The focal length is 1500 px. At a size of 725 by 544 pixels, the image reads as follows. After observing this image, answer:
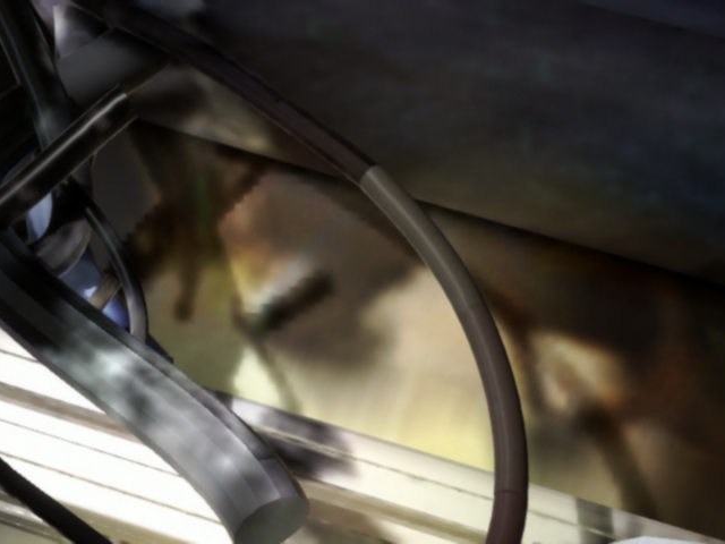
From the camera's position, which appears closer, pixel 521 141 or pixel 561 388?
pixel 521 141

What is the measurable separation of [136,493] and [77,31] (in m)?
0.11

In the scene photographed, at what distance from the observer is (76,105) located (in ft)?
1.17

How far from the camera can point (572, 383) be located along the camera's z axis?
38.0cm

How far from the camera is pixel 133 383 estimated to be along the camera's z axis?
0.29 meters

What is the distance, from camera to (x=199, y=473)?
28.1 centimetres

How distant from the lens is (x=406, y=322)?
391mm

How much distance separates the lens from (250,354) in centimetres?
39.2

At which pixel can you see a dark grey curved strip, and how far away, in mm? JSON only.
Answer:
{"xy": [252, 515], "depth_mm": 272}

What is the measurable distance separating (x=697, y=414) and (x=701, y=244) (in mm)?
43

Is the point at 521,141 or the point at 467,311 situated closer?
the point at 467,311

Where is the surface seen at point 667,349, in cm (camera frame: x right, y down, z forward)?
(7.8, 2.0, 38.2)

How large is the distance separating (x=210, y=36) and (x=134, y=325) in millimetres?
78

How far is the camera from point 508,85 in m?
0.33

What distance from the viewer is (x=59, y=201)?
33.6 centimetres

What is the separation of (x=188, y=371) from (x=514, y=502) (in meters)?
0.13

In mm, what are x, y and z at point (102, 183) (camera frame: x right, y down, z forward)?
(-73, -25, 417)

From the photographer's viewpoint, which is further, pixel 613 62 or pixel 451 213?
pixel 451 213
